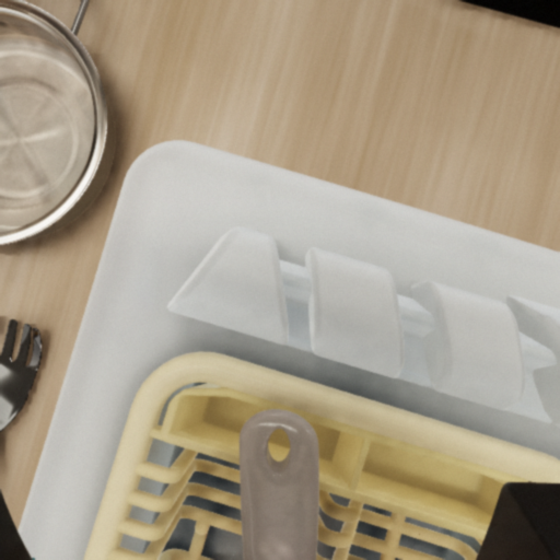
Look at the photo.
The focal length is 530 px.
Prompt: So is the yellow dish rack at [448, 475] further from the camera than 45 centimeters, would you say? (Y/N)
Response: N

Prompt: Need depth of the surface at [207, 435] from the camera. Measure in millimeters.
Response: 162

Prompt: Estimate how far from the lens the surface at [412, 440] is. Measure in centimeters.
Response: 14.5

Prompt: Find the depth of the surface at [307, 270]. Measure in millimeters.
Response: 147

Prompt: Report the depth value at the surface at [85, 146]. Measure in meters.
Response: 0.238

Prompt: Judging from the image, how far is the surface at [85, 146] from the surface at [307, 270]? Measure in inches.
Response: 5.7

